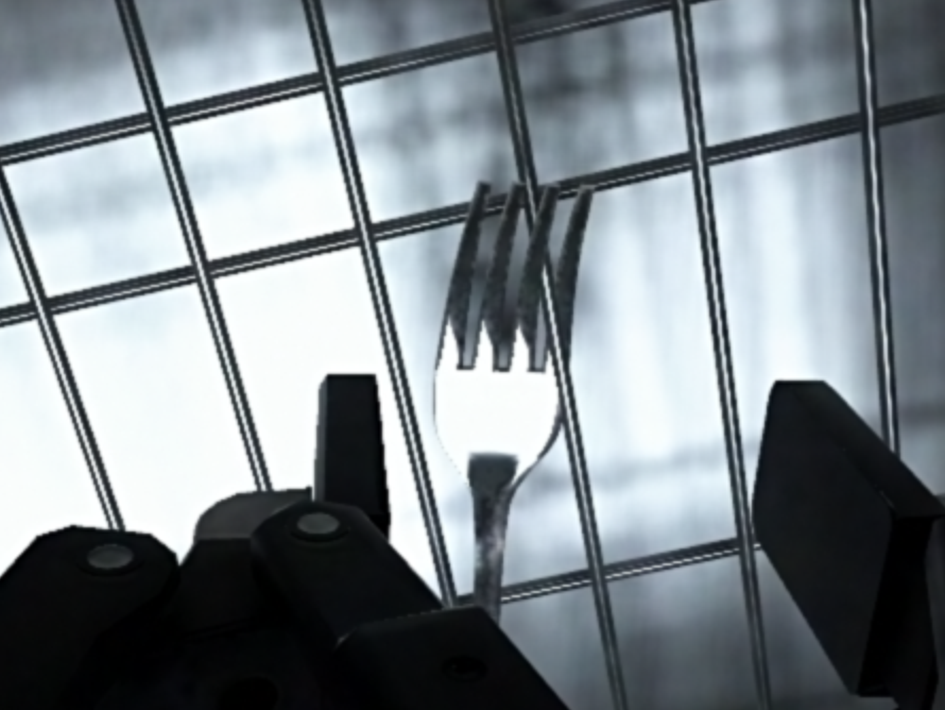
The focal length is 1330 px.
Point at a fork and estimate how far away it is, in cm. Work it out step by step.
Location: (519, 413)
Opposite edges: (433, 402), (560, 402)
Span in the image = 560 - 433 = 127 px
True span ~ 2.2 cm
Distance from the camera = focal length * true span / span in the image = 1330 * 2.2 / 127 = 23.0 cm
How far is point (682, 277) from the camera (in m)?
0.246
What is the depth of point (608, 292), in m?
0.247
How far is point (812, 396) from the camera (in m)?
0.157
